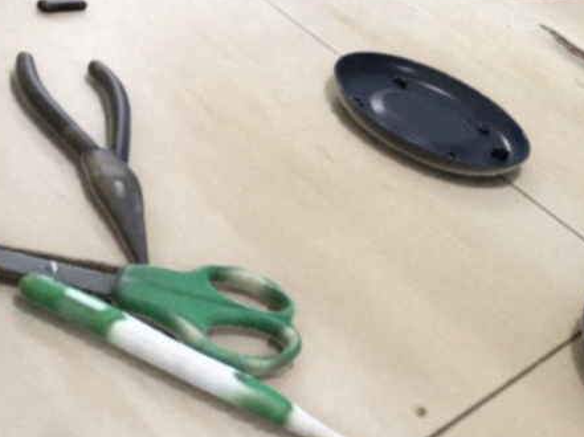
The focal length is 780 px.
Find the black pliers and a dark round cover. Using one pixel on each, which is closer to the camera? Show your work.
Black pliers: at (130, 209), depth ≈ 34.1 cm
Dark round cover: at (423, 101), depth ≈ 57.8 cm
Compare the depths: 34.1 < 57.8
Answer: black pliers
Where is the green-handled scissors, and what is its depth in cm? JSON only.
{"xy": [150, 289], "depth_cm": 30.3}
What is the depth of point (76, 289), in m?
0.295
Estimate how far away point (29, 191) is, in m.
0.340
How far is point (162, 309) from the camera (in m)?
0.297
